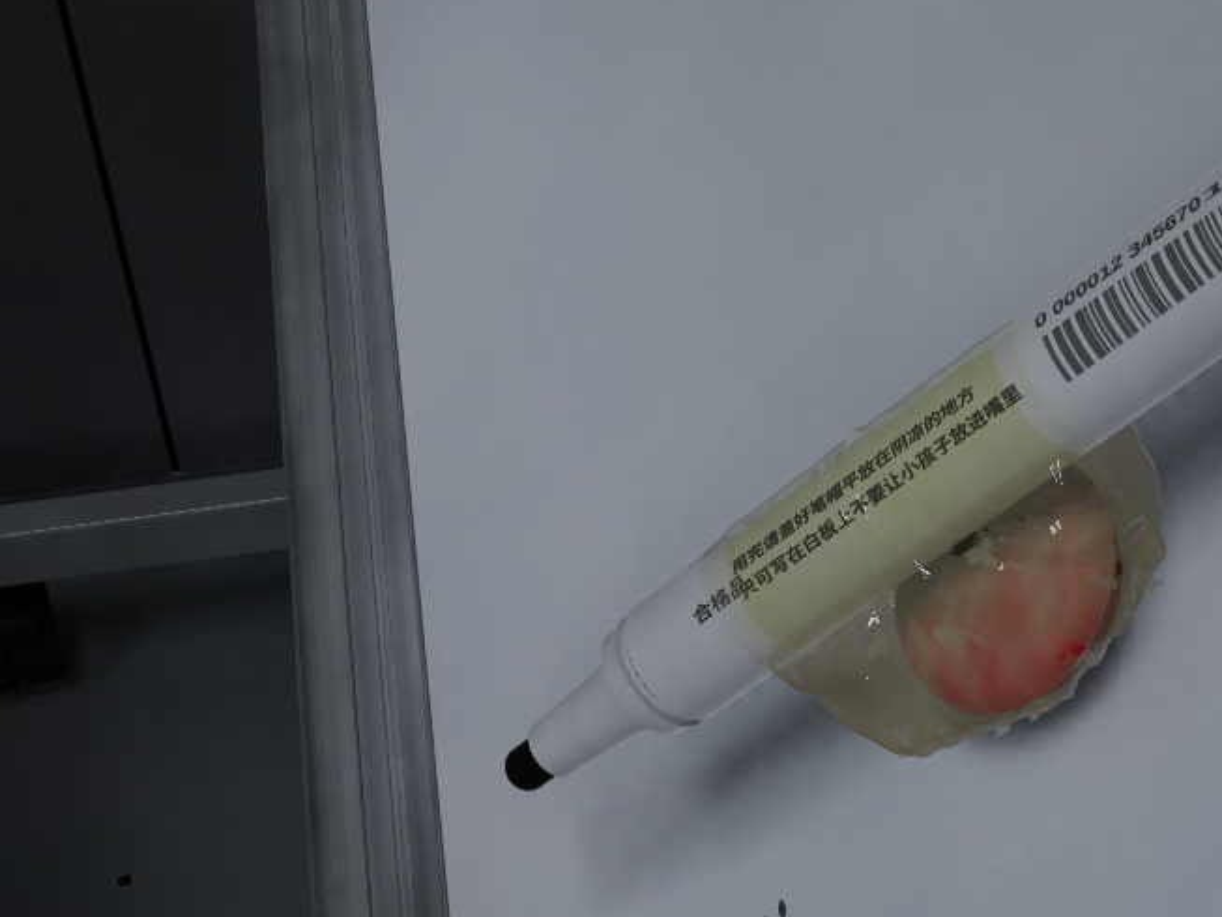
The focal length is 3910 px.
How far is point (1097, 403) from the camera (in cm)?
40.0
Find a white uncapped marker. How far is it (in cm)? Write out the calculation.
Position in the image: (949, 509)
Edges: (931, 374), (1120, 634)
Apparent size = √((1120 - 931)² + (634 - 374)²) = 321 px
Real size ≈ 3.4 cm
Depth = focal length · real size / apparent size = 3910 · 3.4 / 321 = 41.4 cm
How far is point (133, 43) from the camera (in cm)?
140.0
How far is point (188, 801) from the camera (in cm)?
152.1
